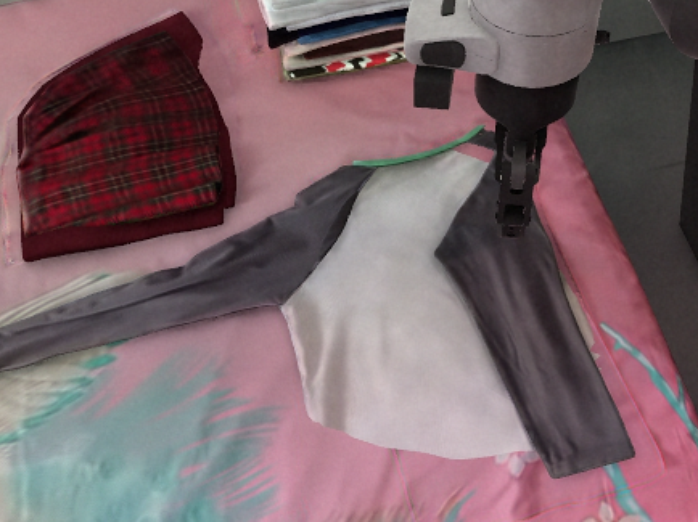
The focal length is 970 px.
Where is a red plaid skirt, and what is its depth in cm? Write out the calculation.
Position in the image: (121, 114)
Edge pixels: (17, 155), (221, 114)
Span in pixels = sqrt((221 - 17)^2 + (155 - 114)^2) = 208 px
Real span: about 24.8 cm
Distance from the camera = focal length * real span / span in pixels = 970 * 24.8 / 208 = 115.7 cm
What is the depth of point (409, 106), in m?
1.162
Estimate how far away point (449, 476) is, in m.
0.849
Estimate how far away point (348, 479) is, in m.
0.867
